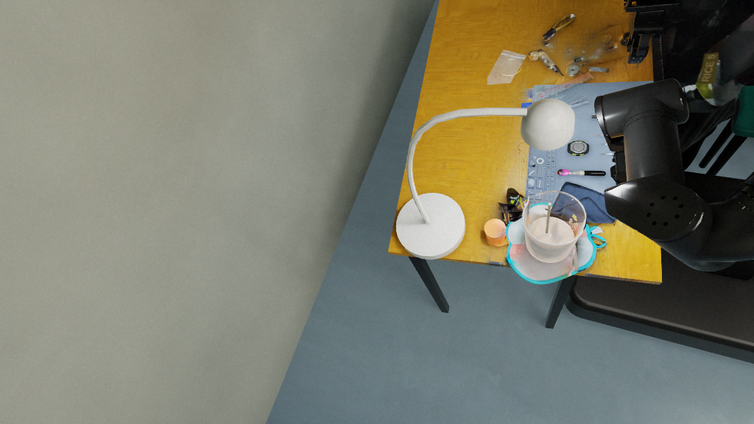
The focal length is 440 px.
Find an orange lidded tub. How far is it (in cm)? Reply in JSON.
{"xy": [498, 236], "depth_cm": 100.5}
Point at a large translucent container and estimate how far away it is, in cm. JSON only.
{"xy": [570, 211], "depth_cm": 93.3}
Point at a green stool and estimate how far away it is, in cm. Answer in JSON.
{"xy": [746, 106], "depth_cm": 136.4}
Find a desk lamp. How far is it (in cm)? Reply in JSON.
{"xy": [429, 235], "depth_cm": 107.2}
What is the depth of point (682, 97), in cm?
68.8
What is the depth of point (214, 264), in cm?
134.1
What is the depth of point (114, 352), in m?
1.081
